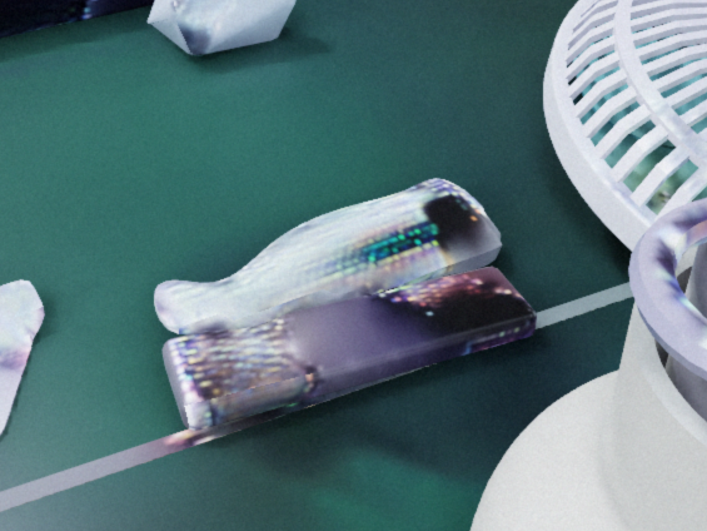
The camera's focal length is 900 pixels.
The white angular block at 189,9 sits 16 in from the camera.
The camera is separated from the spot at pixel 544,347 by 11 in.
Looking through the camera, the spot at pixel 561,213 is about 13 in away.
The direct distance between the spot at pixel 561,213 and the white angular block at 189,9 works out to 8 in.
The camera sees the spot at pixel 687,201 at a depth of 10 in.
